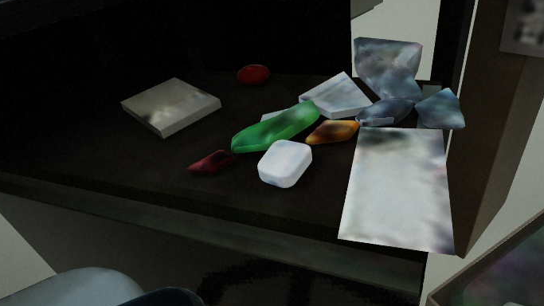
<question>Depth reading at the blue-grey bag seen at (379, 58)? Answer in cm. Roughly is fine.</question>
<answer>It's 41 cm away.</answer>
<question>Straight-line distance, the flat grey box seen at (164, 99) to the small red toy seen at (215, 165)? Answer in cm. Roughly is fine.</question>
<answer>About 16 cm, straight-line.</answer>
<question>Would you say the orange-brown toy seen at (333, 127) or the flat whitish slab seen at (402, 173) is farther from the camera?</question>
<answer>My answer is the orange-brown toy.</answer>
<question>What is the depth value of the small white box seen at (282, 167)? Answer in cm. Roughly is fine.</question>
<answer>Its depth is about 30 cm.</answer>
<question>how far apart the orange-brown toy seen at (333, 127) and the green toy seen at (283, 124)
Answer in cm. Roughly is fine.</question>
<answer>Looks like 5 cm.</answer>
